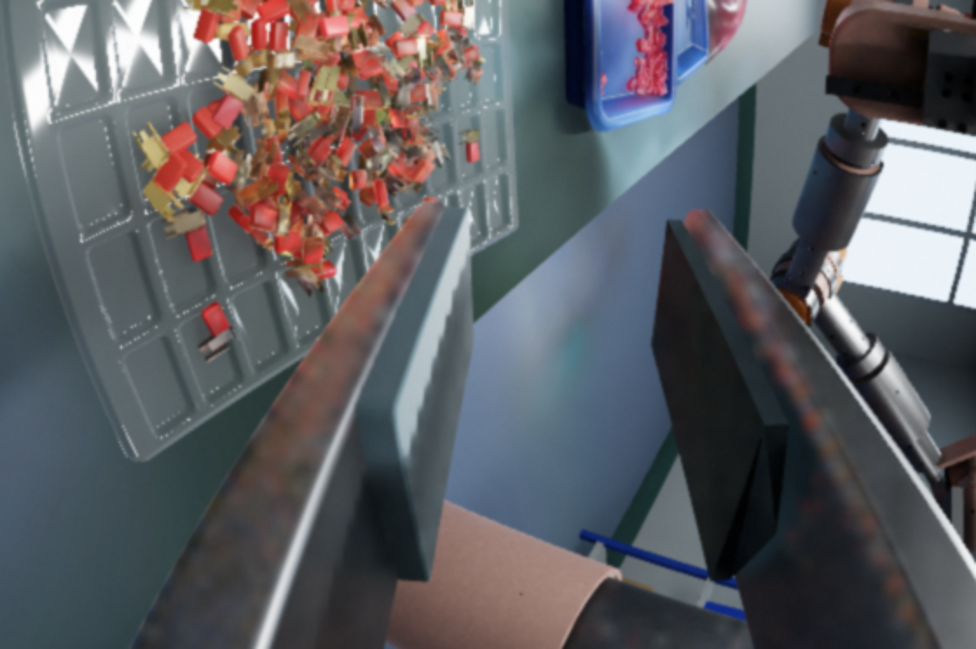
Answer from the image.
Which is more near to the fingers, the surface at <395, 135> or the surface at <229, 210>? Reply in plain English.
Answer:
It's the surface at <229, 210>.
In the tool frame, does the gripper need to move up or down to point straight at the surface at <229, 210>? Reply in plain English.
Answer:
Move the gripper down.
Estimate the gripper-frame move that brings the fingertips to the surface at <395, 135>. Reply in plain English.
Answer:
It's 0.073 m to the left, 0.017 m down and 0.187 m forward.
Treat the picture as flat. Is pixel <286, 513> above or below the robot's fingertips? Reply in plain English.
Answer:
Pixel <286, 513> appears below the robot's fingertips in the picture.
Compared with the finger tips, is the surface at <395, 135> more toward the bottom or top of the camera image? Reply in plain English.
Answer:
The surface at <395, 135> is nearer the top of the camera image than the finger tips.
